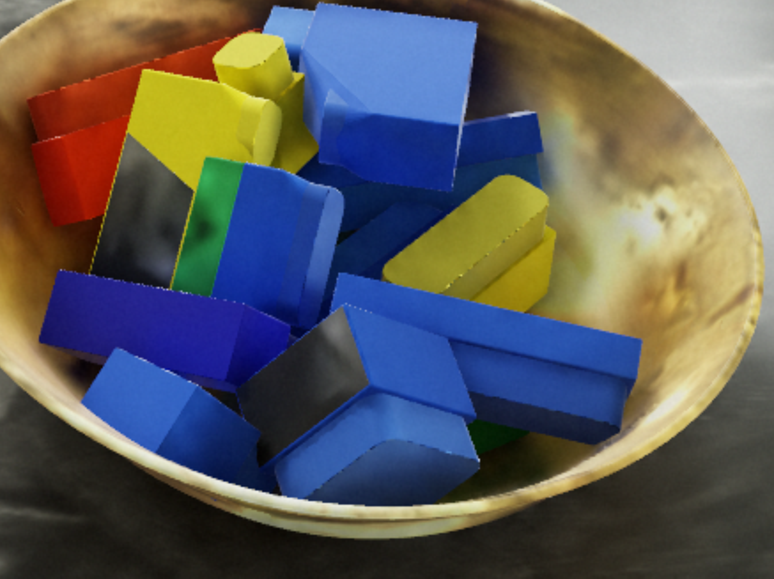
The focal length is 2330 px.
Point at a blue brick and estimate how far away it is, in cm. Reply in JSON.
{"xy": [358, 416], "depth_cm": 87.8}
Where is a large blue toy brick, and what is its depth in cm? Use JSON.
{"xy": [418, 78], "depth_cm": 102.9}
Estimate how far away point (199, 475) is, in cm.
85.3
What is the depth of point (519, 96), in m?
1.10
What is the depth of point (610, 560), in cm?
95.5
